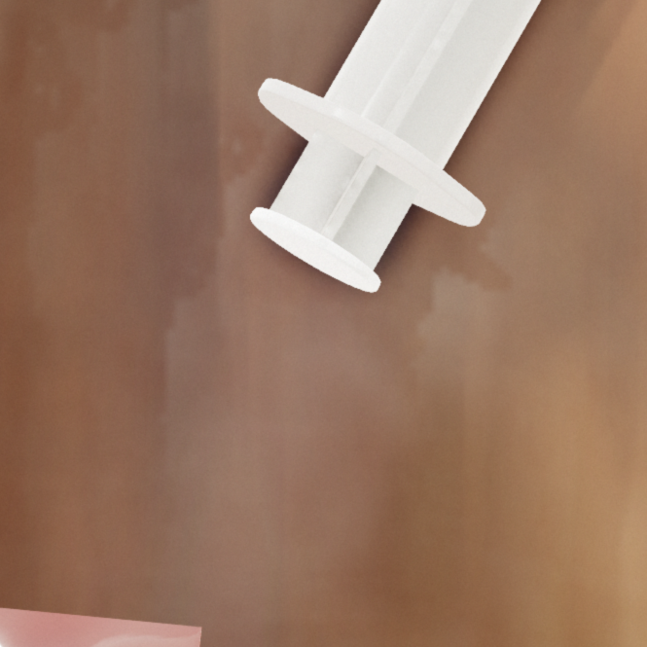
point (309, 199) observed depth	14.6 centimeters.
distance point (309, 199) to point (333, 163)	0.6 centimeters.
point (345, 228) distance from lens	14.7 centimeters.
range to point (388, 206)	14.7 centimeters.
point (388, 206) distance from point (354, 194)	0.9 centimeters.
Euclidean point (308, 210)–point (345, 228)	0.5 centimeters.
